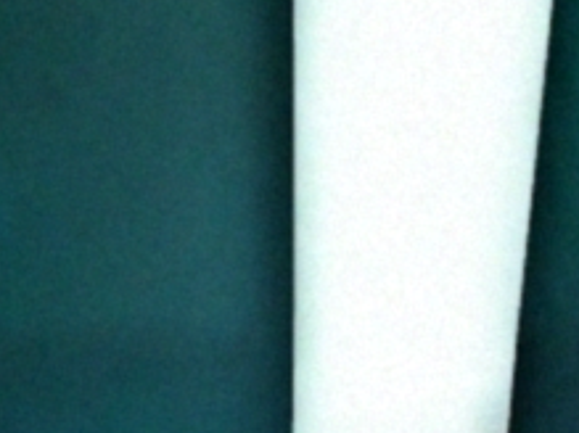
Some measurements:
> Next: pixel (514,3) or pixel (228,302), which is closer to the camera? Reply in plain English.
Pixel (514,3), it seems.
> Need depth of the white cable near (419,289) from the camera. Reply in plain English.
Around 10.3 centimeters.
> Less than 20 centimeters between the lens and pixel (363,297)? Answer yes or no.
Yes.
